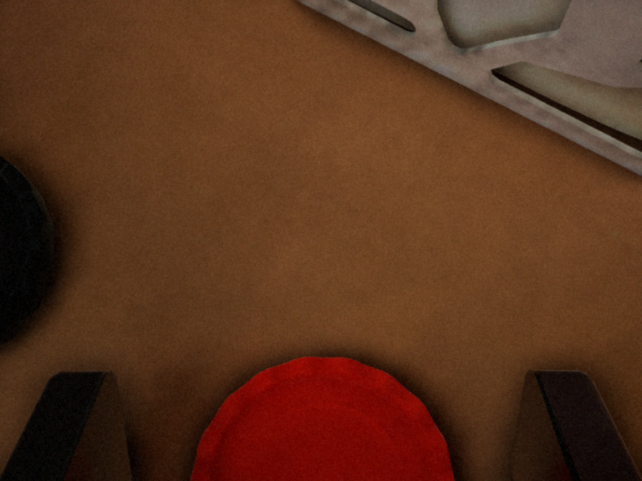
Determine the additional camera distance of pixel (113,133) over pixel (577,383). Answer: 3.0cm
In this picture, how far from the camera is pixel (281,98)? Answer: 11.2cm
How far away does pixel (468,83) sit from the point where this was shot? Answer: 11.0cm
What is the direct line distance between pixel (64,27) and pixel (113,133)? Answer: 2.0cm
Could you tell me how far apart pixel (99,225) and pixel (281,98) really are? Answer: 3.3cm
